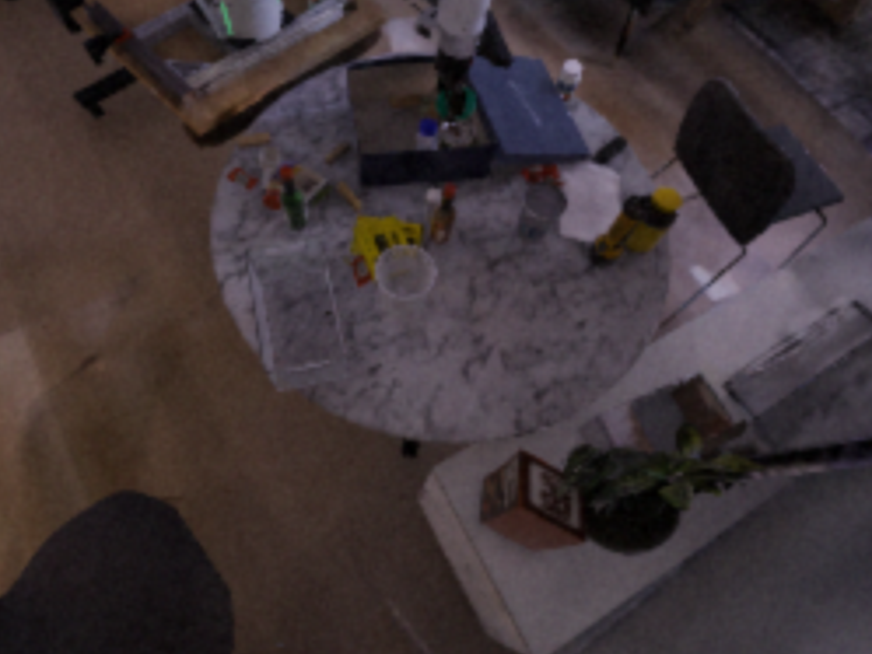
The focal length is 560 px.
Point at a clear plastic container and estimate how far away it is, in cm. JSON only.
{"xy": [295, 306], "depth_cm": 115.3}
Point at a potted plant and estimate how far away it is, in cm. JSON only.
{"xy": [628, 529], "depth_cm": 91.8}
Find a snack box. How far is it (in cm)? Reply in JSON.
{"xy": [530, 487], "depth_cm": 87.9}
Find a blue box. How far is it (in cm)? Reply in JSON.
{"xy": [369, 110], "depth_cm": 139.7}
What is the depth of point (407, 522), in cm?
169.4
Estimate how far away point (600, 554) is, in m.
1.122
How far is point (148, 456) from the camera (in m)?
1.722
